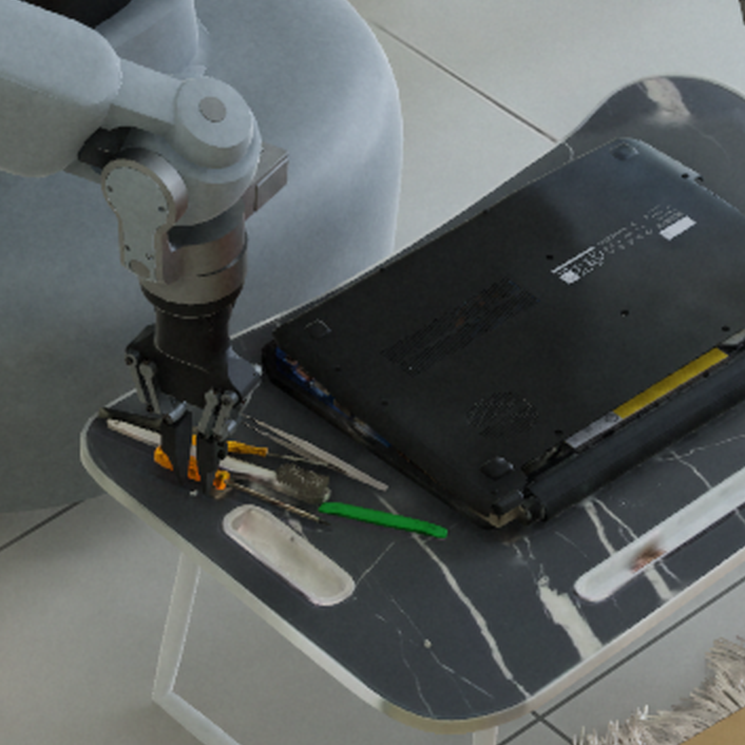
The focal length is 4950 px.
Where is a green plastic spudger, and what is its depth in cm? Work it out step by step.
Location: (366, 518)
Edges: (320, 505), (447, 533)
Size in pixels = sqrt((447 - 320)^2 + (533 - 505)^2) = 130 px
Physical size: about 9.0 cm
Distance from the camera = focal length * physical size / size in pixels = 4950 * 9.0 / 130 = 342.7 cm
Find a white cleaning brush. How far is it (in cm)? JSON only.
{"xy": [283, 482], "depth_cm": 340.8}
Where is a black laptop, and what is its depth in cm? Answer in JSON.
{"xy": [452, 326], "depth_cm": 350.3}
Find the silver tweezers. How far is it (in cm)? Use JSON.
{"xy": [307, 446], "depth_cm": 343.4}
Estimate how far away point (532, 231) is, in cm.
358.1
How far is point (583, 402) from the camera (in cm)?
344.1
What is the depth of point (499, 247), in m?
3.567
